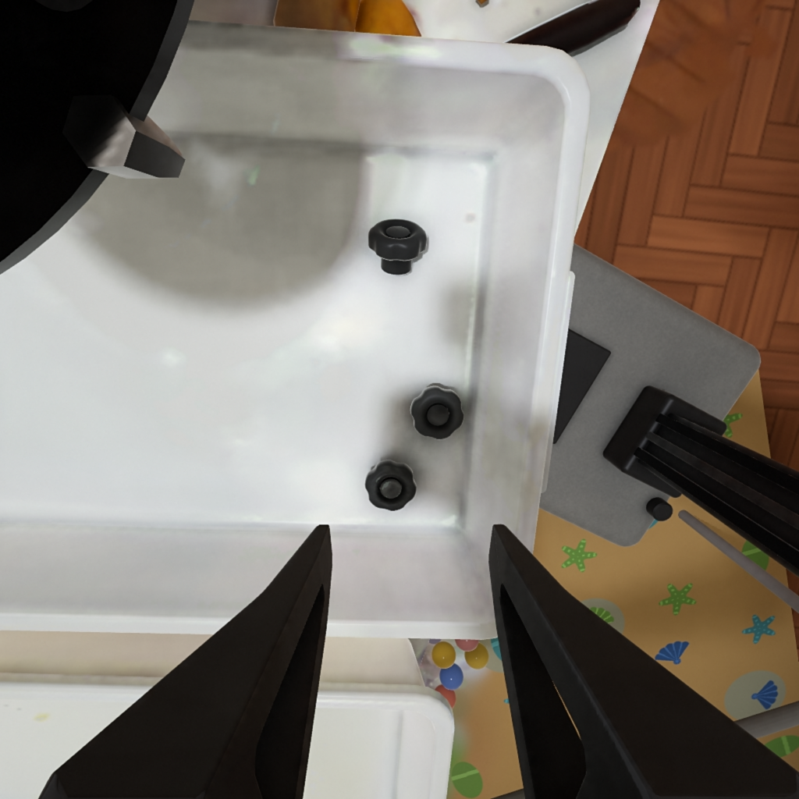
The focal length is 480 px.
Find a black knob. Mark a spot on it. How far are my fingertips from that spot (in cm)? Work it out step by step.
Where the fingertips would meet: at (410, 540), depth: about 12.9 cm
Black knob: at (395, 491), depth: about 32.5 cm
Ahead = object depth - fingertip depth = 32.5 - 12.9 = 19.6 cm
Right of the fingertips: about -0.6 cm
Down from the fingertips: about 2.5 cm
Straight-line distance = sqrt(ahead^2 + right^2 + down^2) = sqrt(19.6^2 + (-0.6)^2 + 2.5^2) = 19.8 cm
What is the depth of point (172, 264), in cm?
30.7
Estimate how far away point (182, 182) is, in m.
0.296
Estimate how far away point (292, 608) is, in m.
0.088
